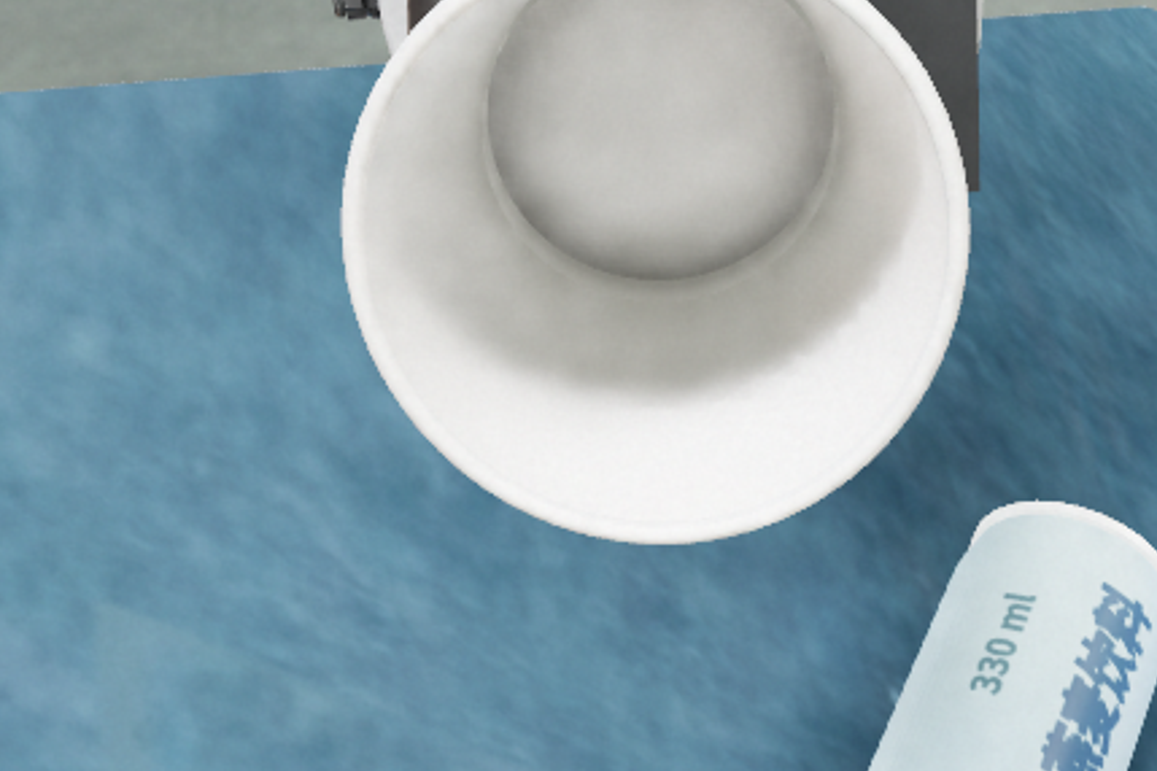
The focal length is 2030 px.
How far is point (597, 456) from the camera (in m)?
0.26
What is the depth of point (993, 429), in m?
0.58
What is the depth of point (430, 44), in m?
0.22
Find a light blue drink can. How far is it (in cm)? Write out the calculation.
Position in the image: (1045, 578)
Endpoints: (919, 655), (1135, 748)
Size in the image = sqrt((1135 - 919)^2 + (748 - 655)^2) = 235 px
Actual size ≈ 5.4 cm
Distance = focal length * actual size / size in the image = 2030 * 5.4 / 235 = 46.6 cm
